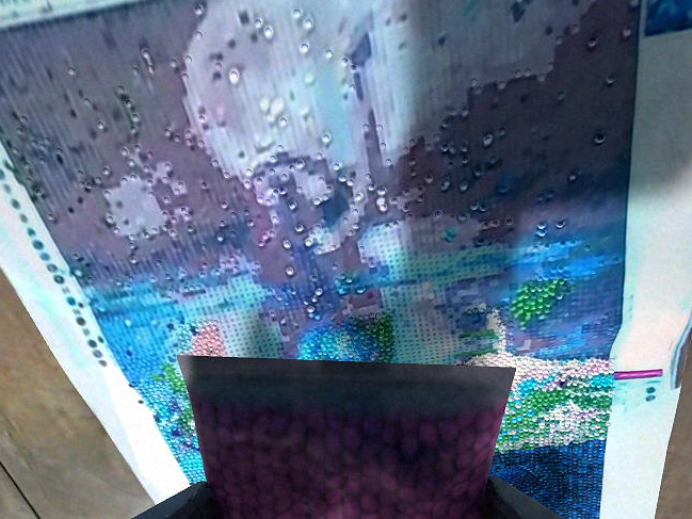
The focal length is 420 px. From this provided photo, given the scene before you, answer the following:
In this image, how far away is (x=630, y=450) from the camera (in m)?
0.213

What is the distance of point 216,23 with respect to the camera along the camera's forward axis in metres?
0.142

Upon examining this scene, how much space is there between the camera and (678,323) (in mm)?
174

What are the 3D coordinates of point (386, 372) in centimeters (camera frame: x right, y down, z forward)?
(0.6, 1.5, 5.7)

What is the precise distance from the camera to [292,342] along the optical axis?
0.639ft

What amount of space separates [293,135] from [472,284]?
0.093 m

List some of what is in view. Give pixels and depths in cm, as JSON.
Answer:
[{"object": "pink bead packet", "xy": [384, 440], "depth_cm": 5.4}]

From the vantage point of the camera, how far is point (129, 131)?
0.161m

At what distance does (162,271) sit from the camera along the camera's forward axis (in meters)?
0.185

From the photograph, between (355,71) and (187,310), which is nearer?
(355,71)

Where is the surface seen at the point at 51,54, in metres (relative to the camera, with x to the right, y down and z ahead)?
(-0.102, -0.071, 0.151)

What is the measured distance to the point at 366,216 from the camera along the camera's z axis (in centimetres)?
16.8

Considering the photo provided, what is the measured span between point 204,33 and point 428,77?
0.253 ft

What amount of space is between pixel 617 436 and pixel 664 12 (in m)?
0.192

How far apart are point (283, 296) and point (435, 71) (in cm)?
10.8

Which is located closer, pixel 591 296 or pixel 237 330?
pixel 591 296

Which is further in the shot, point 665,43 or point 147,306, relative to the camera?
point 147,306

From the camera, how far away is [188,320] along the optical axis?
0.640ft
